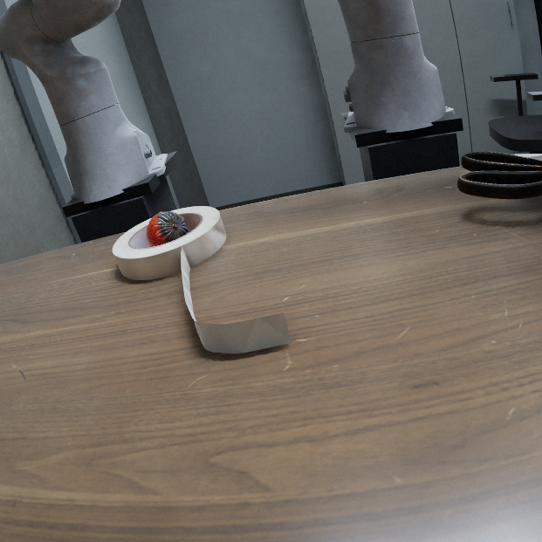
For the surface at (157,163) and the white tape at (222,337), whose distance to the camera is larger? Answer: The surface at (157,163).
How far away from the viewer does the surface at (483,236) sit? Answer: Roughly 34 cm.
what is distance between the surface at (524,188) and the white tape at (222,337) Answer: Roughly 27 cm.
